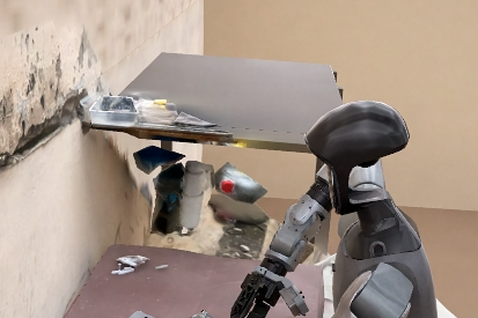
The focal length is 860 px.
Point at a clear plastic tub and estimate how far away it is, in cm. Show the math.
Pixel: (103, 113)
Opposite edges: (89, 112), (138, 112)
Size in pixels = 138 - 89 = 49 px
Real size ~ 11.4 cm
Distance = focal length * real size / size in pixels = 860 * 11.4 / 49 = 200.1 cm
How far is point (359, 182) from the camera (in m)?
1.420
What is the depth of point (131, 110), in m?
2.087
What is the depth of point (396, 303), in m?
1.104
